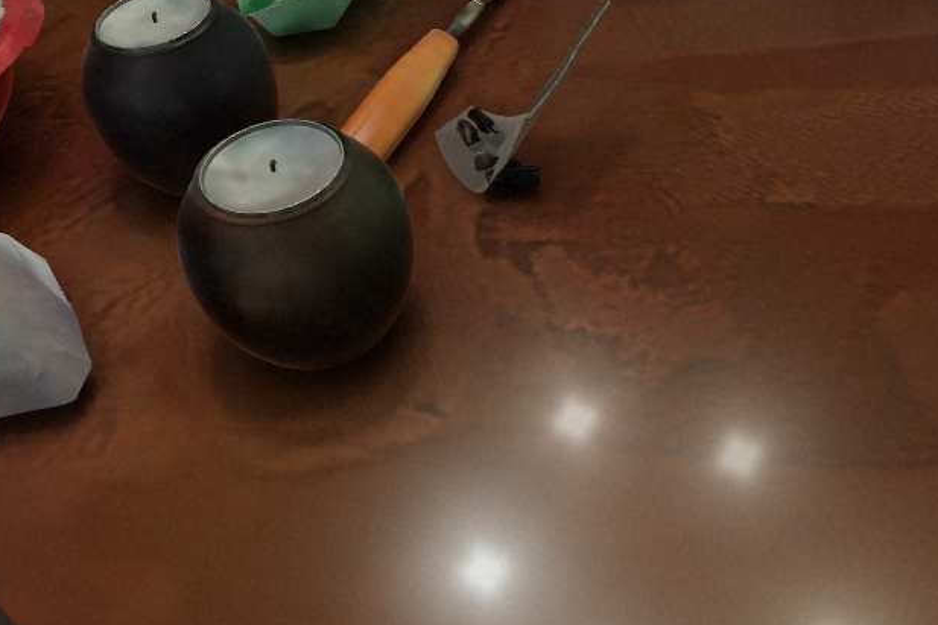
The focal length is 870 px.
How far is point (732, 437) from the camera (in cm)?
23.2
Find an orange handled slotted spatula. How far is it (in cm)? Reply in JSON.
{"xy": [423, 69], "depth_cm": 33.3}
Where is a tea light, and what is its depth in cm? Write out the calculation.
Location: (269, 183)
Edge pixels: (202, 192), (341, 145)
Size in pixels = sqrt((341 - 202)^2 + (192 - 145)^2) = 147 px
Actual size ≈ 3.9 cm
Distance = focal length * actual size / size in pixels = 870 * 3.9 / 147 = 23.1 cm
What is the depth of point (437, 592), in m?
0.215
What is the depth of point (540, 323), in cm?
26.5
